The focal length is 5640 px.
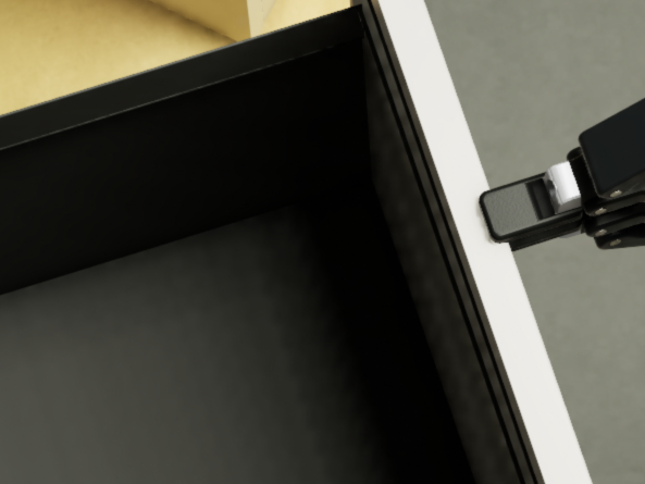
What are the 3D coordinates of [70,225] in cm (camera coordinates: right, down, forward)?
(-11.2, -0.7, 250.5)

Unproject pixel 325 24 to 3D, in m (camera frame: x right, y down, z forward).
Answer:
(0.001, -0.091, 2.363)

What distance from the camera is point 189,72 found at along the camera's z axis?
2365 millimetres

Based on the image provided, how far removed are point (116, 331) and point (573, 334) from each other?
4.468 ft

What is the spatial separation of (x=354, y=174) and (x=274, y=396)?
108 mm

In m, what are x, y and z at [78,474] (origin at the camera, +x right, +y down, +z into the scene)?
(-0.109, 0.105, 2.533)

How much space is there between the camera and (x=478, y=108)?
3.945m

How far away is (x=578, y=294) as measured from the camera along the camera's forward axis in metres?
3.899

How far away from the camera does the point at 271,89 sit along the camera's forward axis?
7.962ft

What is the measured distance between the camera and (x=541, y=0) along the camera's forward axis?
397.0 cm

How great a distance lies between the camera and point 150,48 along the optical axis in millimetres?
2989

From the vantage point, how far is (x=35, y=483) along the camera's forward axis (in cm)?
253.2

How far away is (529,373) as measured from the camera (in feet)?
7.363

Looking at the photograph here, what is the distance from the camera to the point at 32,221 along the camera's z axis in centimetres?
248.5
